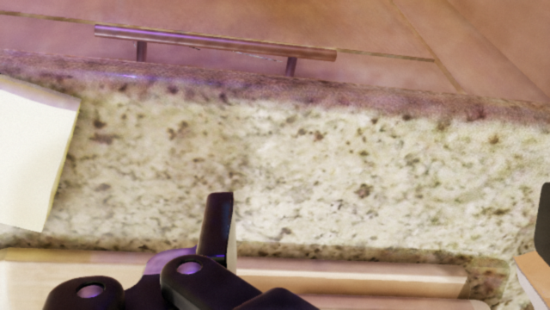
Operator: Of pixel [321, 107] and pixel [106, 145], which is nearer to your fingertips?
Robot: Pixel [321, 107]
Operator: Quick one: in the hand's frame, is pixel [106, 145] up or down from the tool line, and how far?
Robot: Down: 2.5 inches
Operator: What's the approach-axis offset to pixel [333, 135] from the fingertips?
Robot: 9.8 inches
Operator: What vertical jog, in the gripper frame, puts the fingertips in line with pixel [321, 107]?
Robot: Down: 1.5 inches
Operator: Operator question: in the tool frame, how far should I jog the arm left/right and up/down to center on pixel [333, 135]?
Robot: Right: 0.7 inches; down: 2.5 inches
